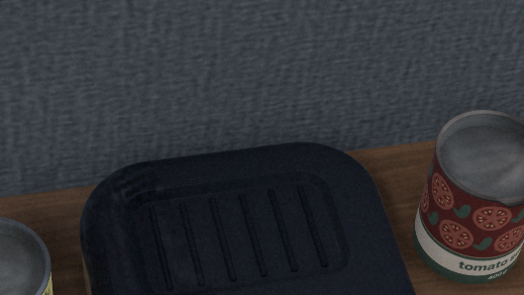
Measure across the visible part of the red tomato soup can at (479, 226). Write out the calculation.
Real size ≈ 6.0 cm
Edges: (419, 207), (523, 241)
Size in the image = √((523 − 419)² + (241 − 207)²) = 109 px
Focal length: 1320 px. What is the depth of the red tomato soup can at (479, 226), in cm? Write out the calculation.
Depth = focal length × real size / size in the image = 1320 × 6.0 / 109 = 72.7 cm
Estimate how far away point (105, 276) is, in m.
0.650
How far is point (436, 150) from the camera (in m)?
0.692
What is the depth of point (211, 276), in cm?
66.3
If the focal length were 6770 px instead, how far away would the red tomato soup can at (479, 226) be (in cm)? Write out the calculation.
Depth = focal length × real size / size in the image = 6770 × 6.0 / 109 = 372.7 cm
